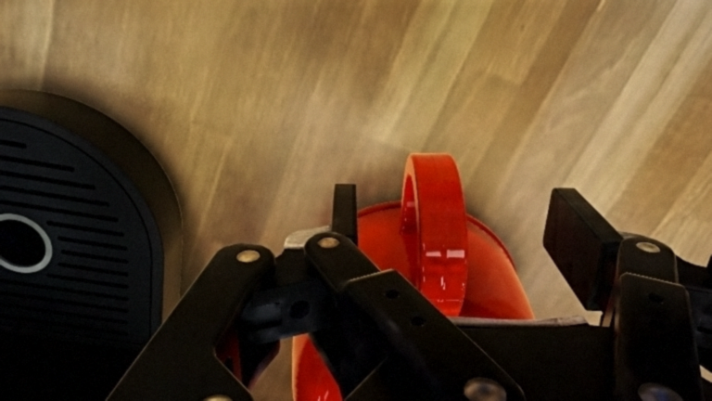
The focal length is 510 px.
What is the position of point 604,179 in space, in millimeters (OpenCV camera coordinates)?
(114, -10, 234)

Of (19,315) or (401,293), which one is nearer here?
(401,293)

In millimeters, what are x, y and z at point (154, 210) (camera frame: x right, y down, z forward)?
(-83, 4, 210)

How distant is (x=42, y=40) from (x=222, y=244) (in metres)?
0.114

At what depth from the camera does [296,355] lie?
198 millimetres

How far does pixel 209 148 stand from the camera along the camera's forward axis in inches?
8.95

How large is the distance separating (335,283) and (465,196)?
0.470 feet

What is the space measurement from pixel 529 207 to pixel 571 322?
0.479 feet

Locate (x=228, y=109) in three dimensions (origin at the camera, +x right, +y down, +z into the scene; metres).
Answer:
(-0.055, -0.039, 0.220)

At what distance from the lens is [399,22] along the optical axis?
20.6 cm

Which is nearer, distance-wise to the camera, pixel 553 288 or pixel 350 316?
pixel 350 316

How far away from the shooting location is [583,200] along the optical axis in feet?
0.502

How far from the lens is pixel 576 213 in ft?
0.479

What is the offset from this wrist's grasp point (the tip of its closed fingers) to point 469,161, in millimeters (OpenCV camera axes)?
(20, -20, 57)

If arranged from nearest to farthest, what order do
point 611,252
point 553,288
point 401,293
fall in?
point 401,293
point 611,252
point 553,288

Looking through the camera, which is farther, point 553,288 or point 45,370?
point 553,288

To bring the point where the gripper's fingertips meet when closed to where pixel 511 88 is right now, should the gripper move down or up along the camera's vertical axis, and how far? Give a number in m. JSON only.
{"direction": "up", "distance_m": 0.050}

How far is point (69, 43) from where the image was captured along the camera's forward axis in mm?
208

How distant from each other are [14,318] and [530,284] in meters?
0.244

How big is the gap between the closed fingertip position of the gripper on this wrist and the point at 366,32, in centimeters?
8.3

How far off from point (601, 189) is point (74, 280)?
0.785 ft

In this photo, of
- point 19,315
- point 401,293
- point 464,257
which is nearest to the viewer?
point 401,293

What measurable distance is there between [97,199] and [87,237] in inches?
0.75

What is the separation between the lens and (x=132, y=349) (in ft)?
0.775

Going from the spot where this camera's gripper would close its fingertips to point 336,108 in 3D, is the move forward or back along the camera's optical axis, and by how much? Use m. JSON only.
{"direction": "forward", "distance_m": 0.047}

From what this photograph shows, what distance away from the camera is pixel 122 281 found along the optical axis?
221 millimetres

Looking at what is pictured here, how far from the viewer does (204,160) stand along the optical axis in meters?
0.230
